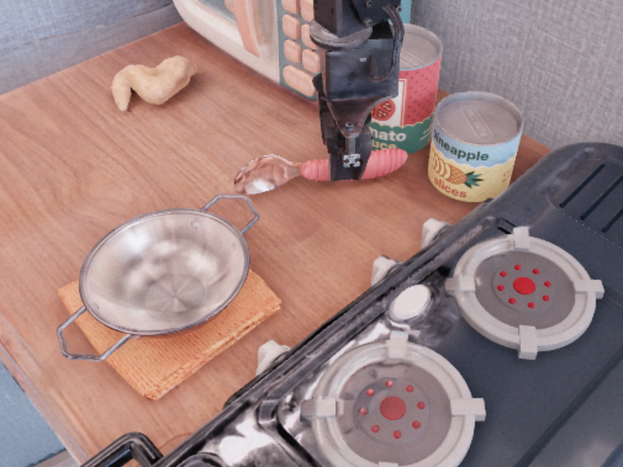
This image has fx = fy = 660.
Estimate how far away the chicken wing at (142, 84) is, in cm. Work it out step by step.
Real size ≈ 6.9 cm
Opposite edges: (112, 91), (193, 74)
Size in the image = √((193 − 112)² + (91 − 74)²) = 83 px
Depth = focal length × real size ÷ size in the image = 660 × 6.9 ÷ 83 = 54.9 cm
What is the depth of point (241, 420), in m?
0.323
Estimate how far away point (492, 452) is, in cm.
32.0
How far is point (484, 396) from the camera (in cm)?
34.1
